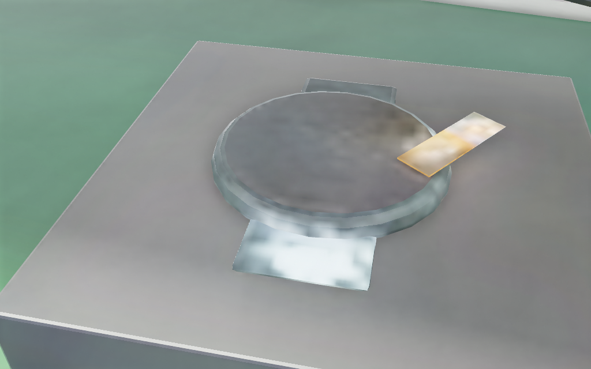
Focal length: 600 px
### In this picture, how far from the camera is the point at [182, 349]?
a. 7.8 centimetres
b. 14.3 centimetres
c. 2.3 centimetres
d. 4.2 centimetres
a. 7.8 centimetres

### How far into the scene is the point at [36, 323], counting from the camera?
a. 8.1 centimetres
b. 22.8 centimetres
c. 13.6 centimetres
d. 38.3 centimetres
a. 8.1 centimetres

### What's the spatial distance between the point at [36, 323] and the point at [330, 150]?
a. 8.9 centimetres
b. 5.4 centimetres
b. 5.4 centimetres

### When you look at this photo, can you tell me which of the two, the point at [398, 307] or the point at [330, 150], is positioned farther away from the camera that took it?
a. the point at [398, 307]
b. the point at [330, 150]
b. the point at [330, 150]

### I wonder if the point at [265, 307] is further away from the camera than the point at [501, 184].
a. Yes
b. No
b. No

